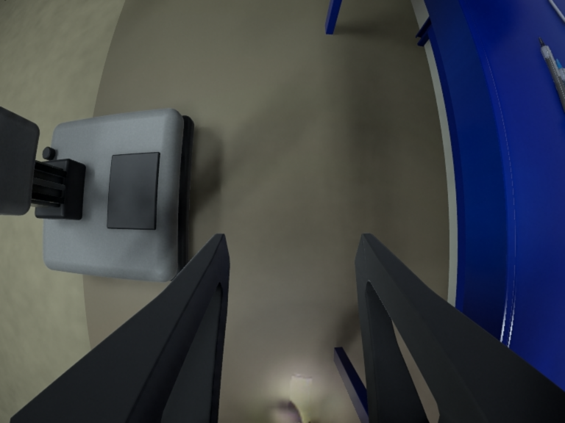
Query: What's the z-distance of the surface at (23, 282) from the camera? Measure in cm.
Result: 84.1 cm
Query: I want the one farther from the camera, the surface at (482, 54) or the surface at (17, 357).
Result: the surface at (17, 357)
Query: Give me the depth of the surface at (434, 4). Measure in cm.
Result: 23.5 cm
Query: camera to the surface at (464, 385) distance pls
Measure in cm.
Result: 3.1 cm
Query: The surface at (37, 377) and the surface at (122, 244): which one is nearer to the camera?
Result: the surface at (122, 244)
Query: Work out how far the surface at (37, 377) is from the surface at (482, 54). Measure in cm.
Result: 166.7 cm
